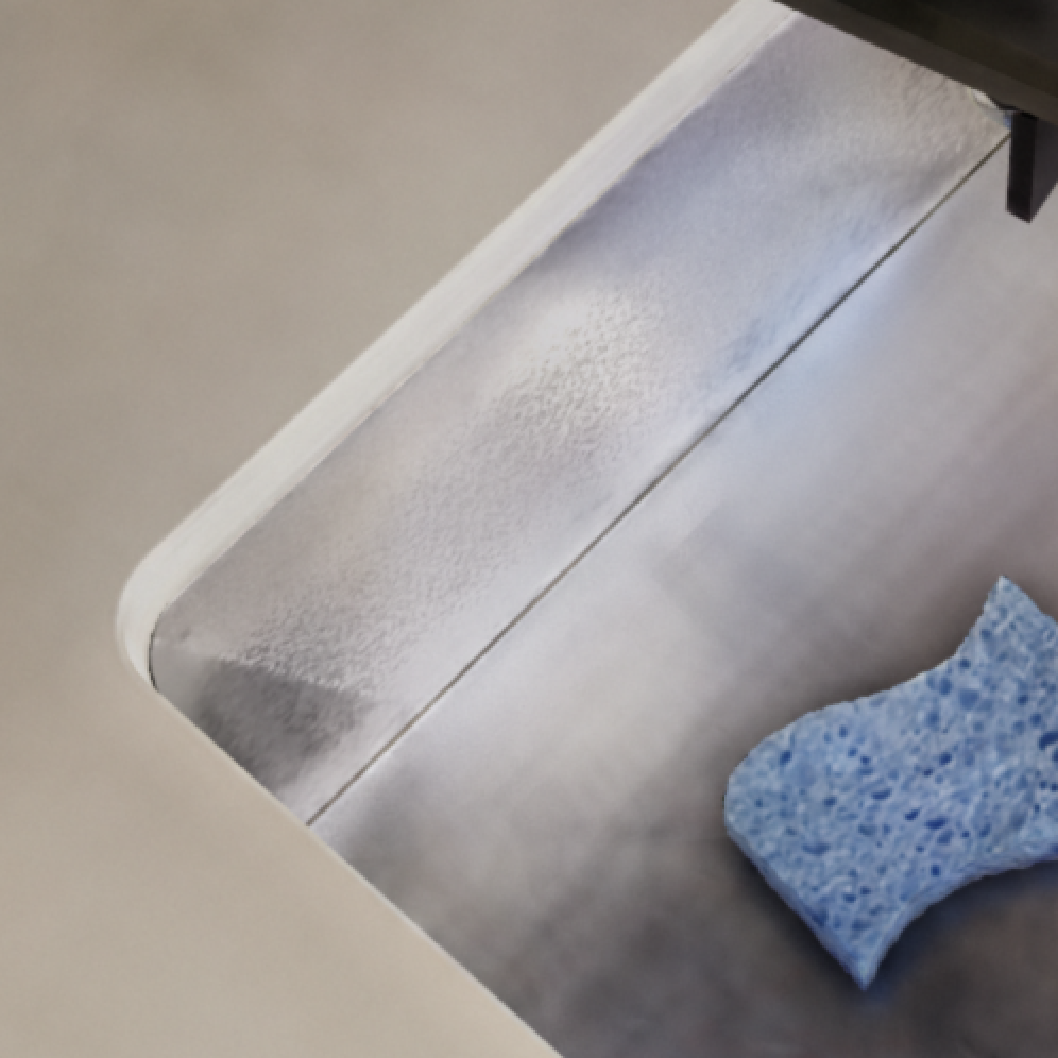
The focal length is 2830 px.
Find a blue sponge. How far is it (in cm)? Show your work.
Pixel: (929, 821)
Edge pixels: (881, 690), (1004, 870)
Apparent span = √((1004 - 881)² + (870 - 690)²) = 218 px
Real span ≈ 5.9 cm
Depth = focal length · real span / apparent span = 2830 · 5.9 / 218 = 76.6 cm
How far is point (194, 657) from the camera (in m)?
0.668
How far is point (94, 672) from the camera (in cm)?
61.2
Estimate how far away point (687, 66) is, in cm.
67.3
